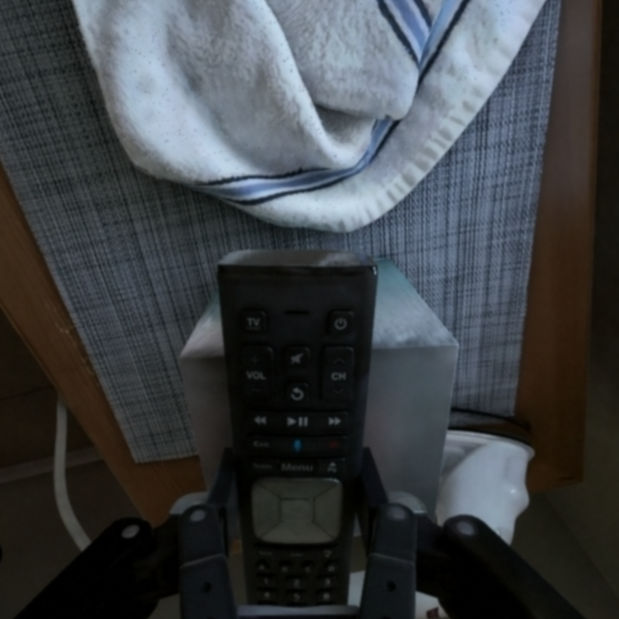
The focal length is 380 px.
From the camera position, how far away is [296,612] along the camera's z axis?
0.285 ft

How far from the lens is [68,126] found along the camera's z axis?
23.0 centimetres

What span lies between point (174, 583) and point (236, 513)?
34mm

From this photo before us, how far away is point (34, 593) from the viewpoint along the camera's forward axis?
711 millimetres

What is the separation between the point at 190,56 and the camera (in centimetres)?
19.6

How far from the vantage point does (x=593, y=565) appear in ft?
1.75

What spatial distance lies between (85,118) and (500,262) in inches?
11.03

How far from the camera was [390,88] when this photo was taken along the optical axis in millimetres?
204

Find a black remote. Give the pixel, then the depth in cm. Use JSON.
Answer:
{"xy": [289, 412], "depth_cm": 12.7}

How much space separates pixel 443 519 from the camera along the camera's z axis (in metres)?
0.26

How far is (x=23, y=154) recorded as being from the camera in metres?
0.23

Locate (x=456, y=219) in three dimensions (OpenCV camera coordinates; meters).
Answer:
(0.097, -0.059, 0.259)

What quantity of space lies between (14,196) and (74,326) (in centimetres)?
9.4

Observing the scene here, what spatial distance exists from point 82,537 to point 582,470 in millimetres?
414

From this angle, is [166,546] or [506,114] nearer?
[166,546]

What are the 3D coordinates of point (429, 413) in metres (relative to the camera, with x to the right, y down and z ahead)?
(0.051, 0.045, 0.163)

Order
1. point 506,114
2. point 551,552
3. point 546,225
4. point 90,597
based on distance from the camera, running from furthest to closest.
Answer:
point 551,552
point 546,225
point 506,114
point 90,597

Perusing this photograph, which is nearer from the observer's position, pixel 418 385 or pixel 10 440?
pixel 418 385
